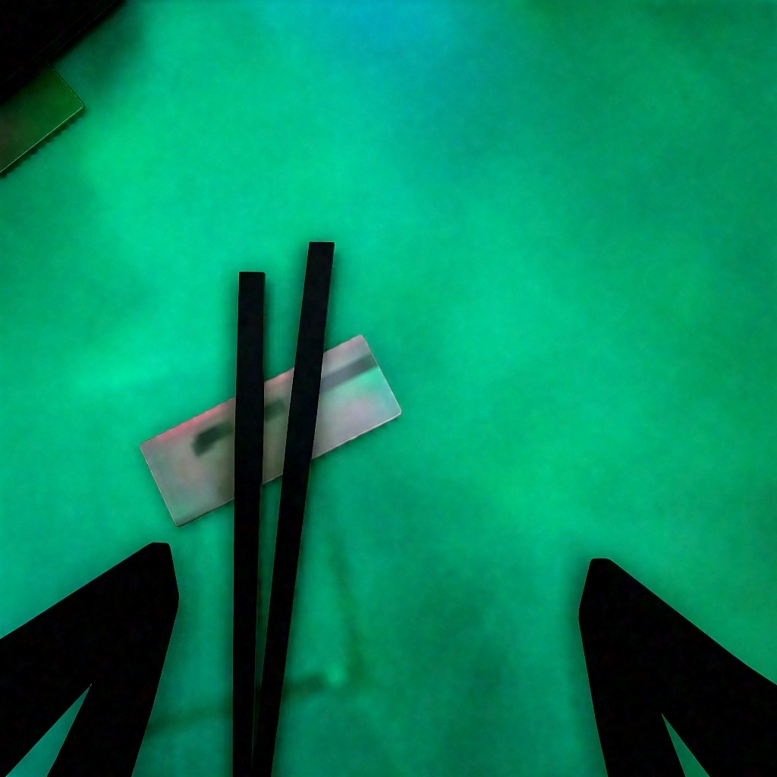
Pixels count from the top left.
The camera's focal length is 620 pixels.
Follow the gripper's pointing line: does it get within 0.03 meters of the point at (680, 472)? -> Nope.
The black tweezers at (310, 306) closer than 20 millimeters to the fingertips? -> Nope.
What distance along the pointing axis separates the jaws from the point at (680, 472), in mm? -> Around 24 millimeters.
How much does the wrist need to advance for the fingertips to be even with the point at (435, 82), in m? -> Around 0.070 meters.
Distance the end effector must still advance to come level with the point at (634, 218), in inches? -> Around 2.1 inches.
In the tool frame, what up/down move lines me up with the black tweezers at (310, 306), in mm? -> 35 millimeters up.
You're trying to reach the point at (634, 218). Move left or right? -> Right.
